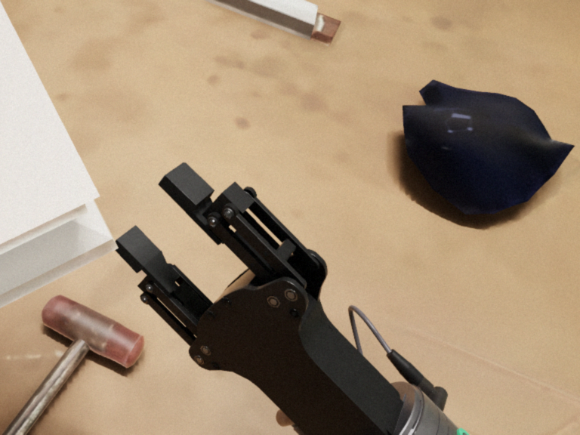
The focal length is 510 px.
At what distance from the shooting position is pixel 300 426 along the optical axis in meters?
0.25

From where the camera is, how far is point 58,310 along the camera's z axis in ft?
1.41

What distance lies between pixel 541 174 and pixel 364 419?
517 millimetres

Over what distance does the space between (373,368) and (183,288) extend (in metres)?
0.10

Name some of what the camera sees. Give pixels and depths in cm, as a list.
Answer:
- mallet (76,318): 42.8 cm
- dark cloth (473,155): 59.3 cm

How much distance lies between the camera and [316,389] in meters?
0.23

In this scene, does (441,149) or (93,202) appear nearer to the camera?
(93,202)

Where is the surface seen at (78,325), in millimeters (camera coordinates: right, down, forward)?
(-181, 93, 425)

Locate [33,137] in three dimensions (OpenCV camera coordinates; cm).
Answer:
(-8.4, -2.6, 16.2)

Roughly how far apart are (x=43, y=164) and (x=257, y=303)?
0.345ft

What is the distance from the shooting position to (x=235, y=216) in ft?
0.68

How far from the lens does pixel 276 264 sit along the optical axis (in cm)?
21.1

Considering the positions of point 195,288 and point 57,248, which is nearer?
point 57,248

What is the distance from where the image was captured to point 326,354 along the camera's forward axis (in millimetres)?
229

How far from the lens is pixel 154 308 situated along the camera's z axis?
0.26m

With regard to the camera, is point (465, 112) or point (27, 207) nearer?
point (27, 207)

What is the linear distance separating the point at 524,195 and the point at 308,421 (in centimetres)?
48.8

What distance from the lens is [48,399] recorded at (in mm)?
397
